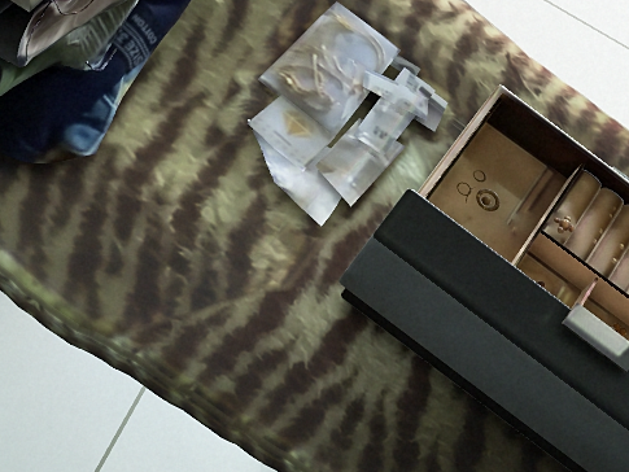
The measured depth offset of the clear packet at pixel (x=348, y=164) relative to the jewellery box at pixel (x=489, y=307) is 238 millimeters.
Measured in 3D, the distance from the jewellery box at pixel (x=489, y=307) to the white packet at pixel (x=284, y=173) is 250 millimeters.
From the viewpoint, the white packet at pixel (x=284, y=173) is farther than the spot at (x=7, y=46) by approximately 139 millimeters.
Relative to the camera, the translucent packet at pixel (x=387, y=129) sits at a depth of 1016 millimeters.
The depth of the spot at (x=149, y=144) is 964 millimeters.
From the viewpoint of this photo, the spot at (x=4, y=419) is 1766 millimeters away.
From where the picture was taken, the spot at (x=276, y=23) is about 1036 millimeters away.
